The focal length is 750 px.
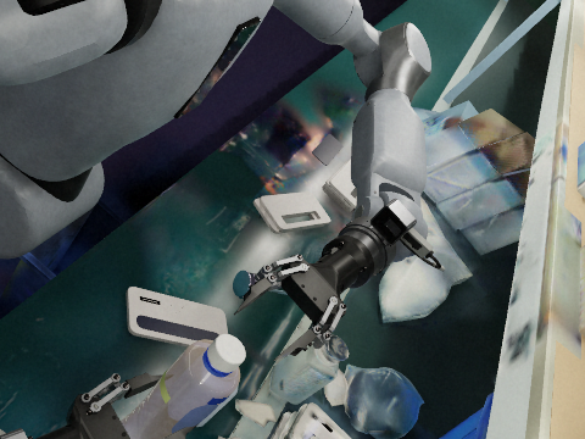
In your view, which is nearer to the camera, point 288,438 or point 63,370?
point 63,370

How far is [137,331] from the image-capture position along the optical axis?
1.015 m

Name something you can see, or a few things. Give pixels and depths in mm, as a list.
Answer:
- white rectangular slab [150,321]: 1040 mm
- translucent whitish bottle [306,373]: 1055 mm
- plastic bag [382,389]: 1136 mm
- white bottle cap [227,348]: 762 mm

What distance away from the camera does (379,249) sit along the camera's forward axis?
3.091 ft

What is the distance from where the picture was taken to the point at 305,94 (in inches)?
71.90

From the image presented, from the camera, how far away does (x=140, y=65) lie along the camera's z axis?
0.739 meters

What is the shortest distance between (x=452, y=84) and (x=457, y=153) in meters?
0.728

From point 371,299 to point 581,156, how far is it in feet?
2.062

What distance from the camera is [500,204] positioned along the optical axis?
6.243ft

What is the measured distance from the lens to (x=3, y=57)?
595 millimetres

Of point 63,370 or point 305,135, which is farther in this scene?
point 305,135

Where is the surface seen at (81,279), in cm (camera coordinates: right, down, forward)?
(-28.6, 8.2, 102.6)

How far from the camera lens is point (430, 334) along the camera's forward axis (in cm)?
147.4

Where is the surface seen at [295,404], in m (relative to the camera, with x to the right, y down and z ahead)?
(0.005, 0.270, 1.097)

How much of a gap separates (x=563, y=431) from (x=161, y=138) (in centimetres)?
237.3

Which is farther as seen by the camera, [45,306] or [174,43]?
[45,306]

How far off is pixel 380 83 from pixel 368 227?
0.311m

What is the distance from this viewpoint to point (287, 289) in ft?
2.872
